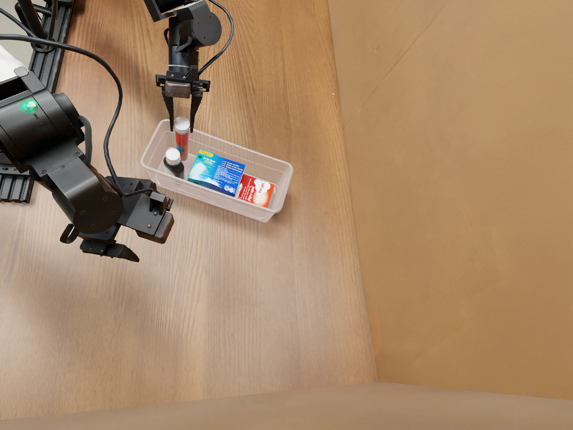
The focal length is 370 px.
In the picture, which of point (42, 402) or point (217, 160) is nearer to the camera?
point (42, 402)

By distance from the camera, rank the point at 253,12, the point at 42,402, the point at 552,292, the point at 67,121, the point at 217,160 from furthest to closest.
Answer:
the point at 253,12 → the point at 217,160 → the point at 42,402 → the point at 552,292 → the point at 67,121

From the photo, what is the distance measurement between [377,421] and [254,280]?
0.48 m

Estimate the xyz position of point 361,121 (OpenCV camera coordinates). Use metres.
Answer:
(0.193, -0.241, 0.956)

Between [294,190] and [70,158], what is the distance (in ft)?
1.94

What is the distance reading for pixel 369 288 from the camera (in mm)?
869

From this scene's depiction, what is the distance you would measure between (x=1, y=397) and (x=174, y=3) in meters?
0.77

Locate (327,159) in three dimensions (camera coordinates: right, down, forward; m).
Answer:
(0.110, -0.150, 1.005)

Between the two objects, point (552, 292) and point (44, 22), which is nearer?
point (552, 292)

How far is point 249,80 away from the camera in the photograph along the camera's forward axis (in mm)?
1041

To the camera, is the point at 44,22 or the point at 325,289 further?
the point at 44,22

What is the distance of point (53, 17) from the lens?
1.583 feet

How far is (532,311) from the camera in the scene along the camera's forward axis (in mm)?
485

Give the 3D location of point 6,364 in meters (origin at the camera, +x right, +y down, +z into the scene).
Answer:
(-0.510, 0.272, 0.672)

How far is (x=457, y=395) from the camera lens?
541mm

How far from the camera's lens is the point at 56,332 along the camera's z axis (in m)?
0.71

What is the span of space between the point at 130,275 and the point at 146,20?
0.72 metres

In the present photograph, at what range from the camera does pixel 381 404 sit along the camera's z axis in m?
0.51

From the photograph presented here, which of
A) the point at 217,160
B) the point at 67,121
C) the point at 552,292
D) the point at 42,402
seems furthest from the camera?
the point at 217,160

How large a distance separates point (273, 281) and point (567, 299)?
0.55 m

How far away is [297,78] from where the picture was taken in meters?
1.09

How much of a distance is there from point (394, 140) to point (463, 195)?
0.802 feet

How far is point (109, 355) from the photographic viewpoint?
716mm
